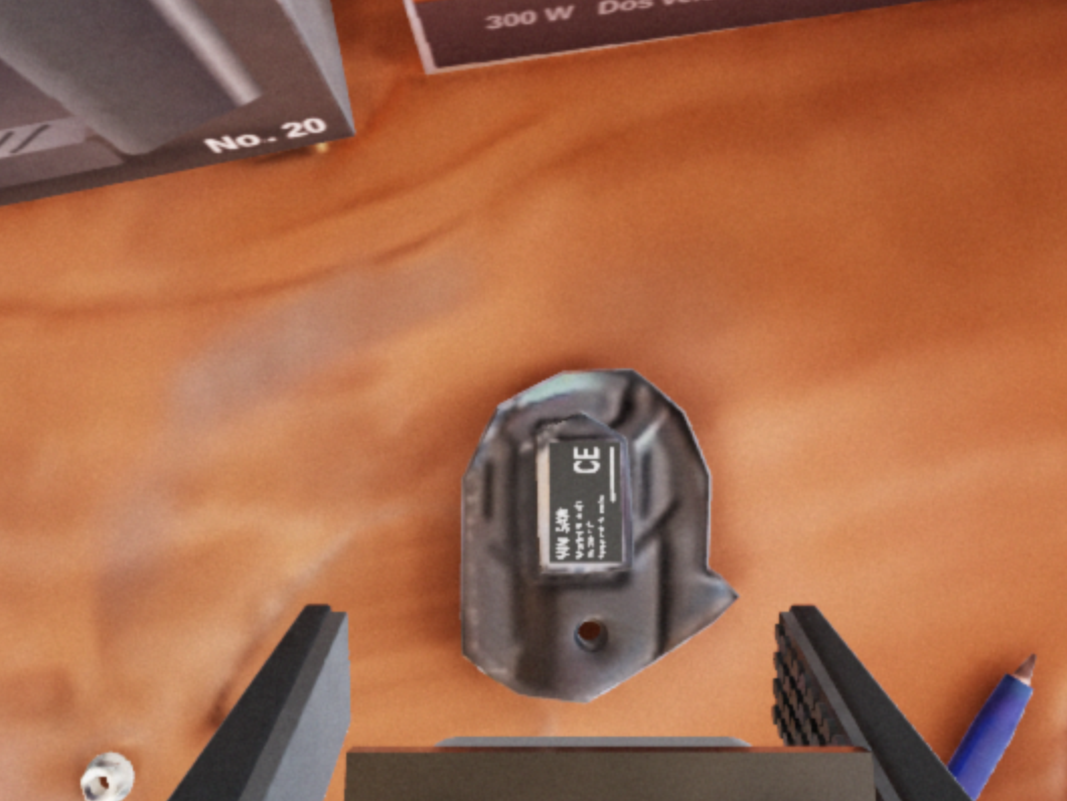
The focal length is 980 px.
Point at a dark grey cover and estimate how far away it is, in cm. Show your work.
Position in the image: (546, 504)
Opposite edges: (600, 368), (600, 694)
Span in the image = 694 - 368 = 326 px
True span ~ 8.1 cm
Distance from the camera = focal length * true span / span in the image = 980 * 8.1 / 326 = 24.3 cm
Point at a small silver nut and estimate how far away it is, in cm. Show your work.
Position in the image: (109, 761)
Opposite edges: (83, 778), (134, 778)
Span in the image = 134 - 83 = 51 px
True span ~ 1.2 cm
Distance from the camera = focal length * true span / span in the image = 980 * 1.2 / 51 = 23.1 cm
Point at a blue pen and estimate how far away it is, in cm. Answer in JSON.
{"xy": [989, 741], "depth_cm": 24.8}
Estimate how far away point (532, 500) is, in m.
0.25
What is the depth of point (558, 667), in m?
0.24
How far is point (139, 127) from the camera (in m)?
0.24
